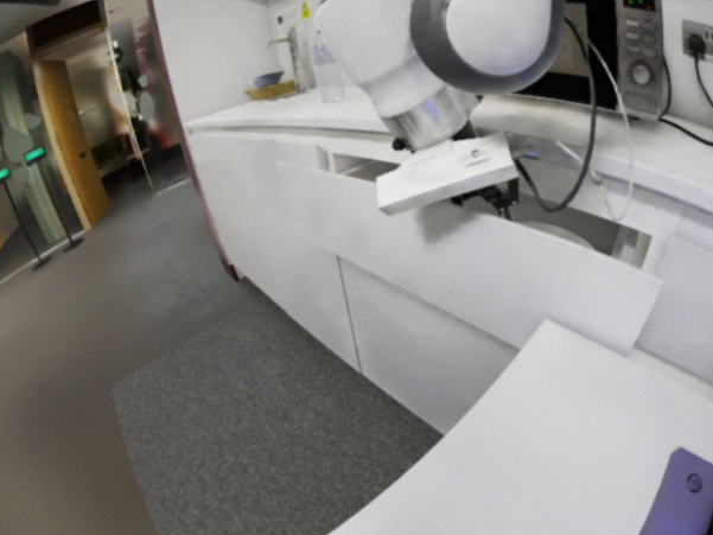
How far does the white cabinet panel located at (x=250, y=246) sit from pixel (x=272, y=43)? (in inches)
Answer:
Going straight from pixel (x=272, y=43) to the white cabinet panel located at (x=250, y=246) covers 33.4 in.
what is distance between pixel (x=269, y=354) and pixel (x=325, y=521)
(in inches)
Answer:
The distance of pixel (x=269, y=354) from pixel (x=325, y=521) is about 28.5 in.
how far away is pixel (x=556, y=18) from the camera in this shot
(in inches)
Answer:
The estimated depth of pixel (x=556, y=18) from the camera is 5.4 in.
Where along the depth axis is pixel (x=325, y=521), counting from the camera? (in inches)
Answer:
Pixel (x=325, y=521) is at a depth of 29.2 in.
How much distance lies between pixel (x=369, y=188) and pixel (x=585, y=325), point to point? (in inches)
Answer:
The Euclidean distance from pixel (x=369, y=188) to pixel (x=585, y=325) measures 11.9 in.
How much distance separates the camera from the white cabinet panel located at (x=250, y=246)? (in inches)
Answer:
The camera sees the white cabinet panel located at (x=250, y=246) at a depth of 50.7 in.
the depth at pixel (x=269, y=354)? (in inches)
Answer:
In camera coordinates, pixel (x=269, y=354) has a depth of 51.8 in.
